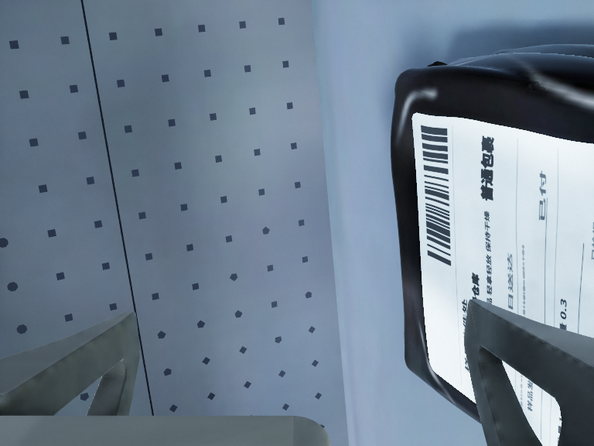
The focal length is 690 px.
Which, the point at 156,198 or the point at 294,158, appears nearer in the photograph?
the point at 156,198

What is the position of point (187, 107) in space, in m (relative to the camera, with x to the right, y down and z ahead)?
(-0.063, -0.066, 0.395)

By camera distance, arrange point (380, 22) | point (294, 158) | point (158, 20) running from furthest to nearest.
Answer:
1. point (294, 158)
2. point (158, 20)
3. point (380, 22)

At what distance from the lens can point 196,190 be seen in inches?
16.06

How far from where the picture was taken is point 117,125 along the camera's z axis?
0.38 metres

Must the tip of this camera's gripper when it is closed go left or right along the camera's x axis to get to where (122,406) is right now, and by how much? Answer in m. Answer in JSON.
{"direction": "left", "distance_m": 0.045}

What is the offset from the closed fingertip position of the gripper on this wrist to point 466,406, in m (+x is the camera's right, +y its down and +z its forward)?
(0.060, 0.038, 0.061)

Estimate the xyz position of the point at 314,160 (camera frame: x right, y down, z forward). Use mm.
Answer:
(11, -40, 439)

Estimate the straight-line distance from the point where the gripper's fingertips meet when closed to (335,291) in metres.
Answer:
0.28

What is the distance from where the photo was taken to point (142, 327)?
16.14 inches

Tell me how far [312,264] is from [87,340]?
310mm

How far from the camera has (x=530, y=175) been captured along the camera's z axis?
19.5 centimetres

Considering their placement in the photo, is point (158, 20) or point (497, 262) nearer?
point (497, 262)

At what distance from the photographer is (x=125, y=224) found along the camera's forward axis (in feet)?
1.29

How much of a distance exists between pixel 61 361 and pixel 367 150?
0.28 m

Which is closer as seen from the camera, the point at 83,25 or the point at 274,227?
the point at 83,25

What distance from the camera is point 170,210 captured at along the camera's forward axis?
0.40m

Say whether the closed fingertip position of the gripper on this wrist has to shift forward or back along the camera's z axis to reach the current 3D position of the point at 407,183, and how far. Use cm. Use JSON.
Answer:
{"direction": "forward", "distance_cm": 6.2}

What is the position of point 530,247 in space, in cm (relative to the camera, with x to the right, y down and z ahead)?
(6.8, 0.7, 20.0)

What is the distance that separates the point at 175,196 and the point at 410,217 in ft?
0.62

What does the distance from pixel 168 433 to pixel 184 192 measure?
12.17 inches

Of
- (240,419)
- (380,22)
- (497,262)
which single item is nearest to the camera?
(240,419)

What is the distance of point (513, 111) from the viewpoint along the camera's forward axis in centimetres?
19.7

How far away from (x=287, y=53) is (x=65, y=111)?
135 millimetres

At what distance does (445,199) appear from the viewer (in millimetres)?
230

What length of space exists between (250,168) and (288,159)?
0.03 meters

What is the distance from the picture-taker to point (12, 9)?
1.135 ft
